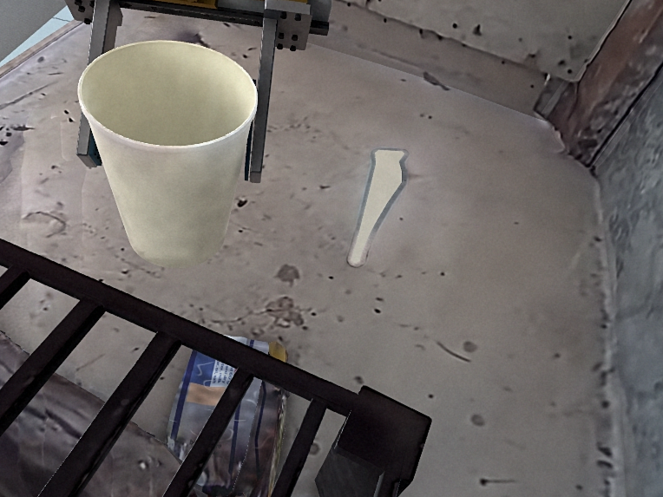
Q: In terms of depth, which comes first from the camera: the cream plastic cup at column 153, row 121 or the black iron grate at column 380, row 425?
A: black iron grate
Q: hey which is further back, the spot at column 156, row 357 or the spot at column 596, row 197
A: spot at column 596, row 197
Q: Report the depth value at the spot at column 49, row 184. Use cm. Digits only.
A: 53.2
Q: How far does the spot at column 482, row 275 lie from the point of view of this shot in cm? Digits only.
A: 57.0
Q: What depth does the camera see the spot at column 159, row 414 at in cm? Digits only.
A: 41.2
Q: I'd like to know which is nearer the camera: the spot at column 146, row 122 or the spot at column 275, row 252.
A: spot at column 146, row 122
